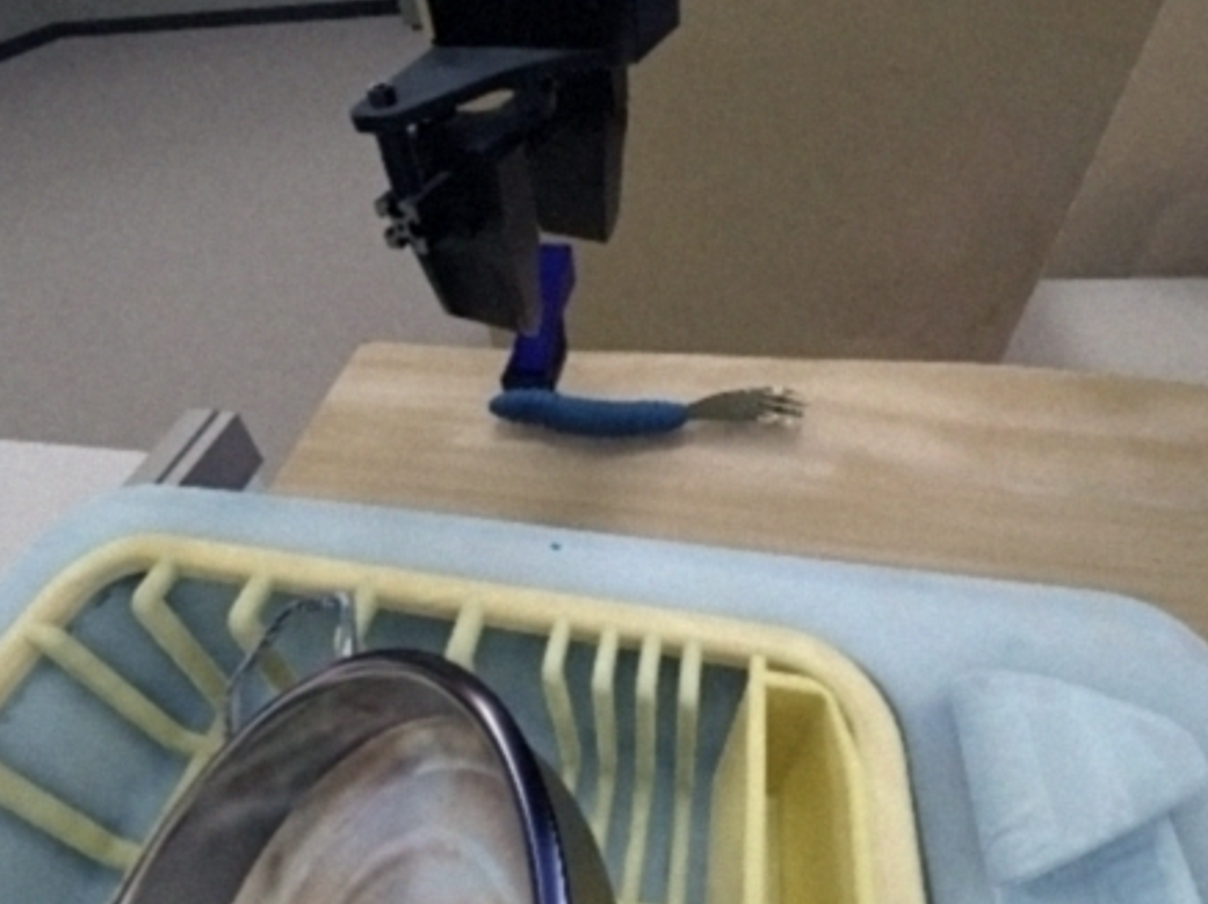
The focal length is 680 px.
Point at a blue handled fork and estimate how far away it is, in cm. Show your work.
Pixel: (518, 407)
Edges: (492, 413), (803, 413)
Size in the image = 803 − 492 = 311 px
Actual size ≈ 13.3 cm
Depth = focal length × actual size / size in the image = 680 × 13.3 / 311 = 29.1 cm
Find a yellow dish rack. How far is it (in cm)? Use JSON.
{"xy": [800, 722], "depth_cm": 13.0}
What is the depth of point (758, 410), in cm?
29.4
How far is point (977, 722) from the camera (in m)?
0.116
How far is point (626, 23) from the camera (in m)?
0.127
